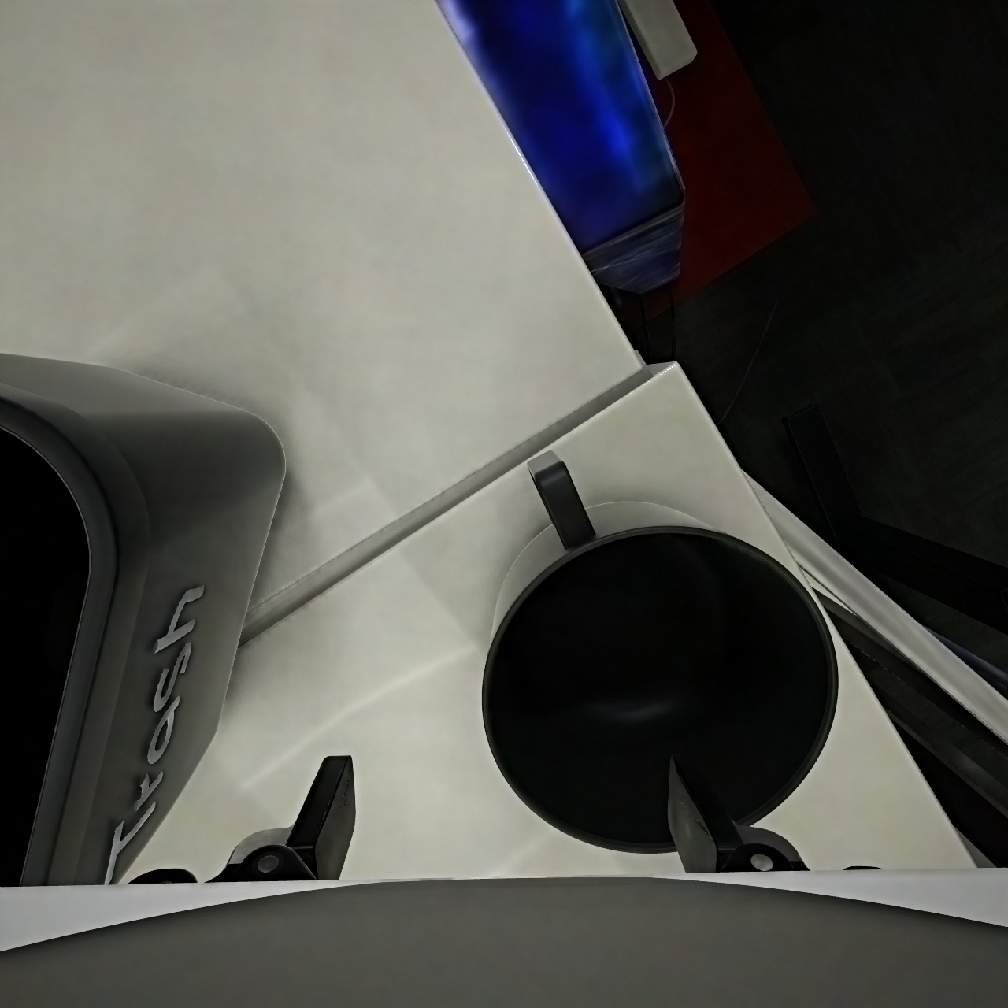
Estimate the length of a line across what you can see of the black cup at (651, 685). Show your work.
True size ≈ 13.3 cm
Opposite edges: (494, 611), (814, 763)
Apparent size = sqrt((814 - 494)^2 + (763 - 611)^2) = 354 px
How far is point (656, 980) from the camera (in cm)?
1.6
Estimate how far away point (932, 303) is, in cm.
130.4
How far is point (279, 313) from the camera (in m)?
0.290
